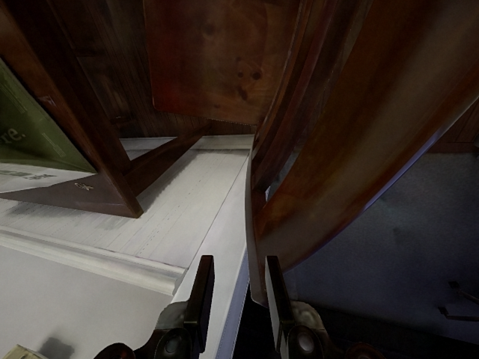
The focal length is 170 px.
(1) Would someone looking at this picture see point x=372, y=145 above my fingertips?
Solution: Yes
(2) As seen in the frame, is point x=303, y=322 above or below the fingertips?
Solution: Below
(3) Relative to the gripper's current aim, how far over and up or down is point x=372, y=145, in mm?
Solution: 80 right and 72 up
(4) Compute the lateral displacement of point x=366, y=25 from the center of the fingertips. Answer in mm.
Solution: 86 right
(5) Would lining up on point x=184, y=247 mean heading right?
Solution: No
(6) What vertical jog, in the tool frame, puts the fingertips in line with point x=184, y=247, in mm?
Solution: 244 down
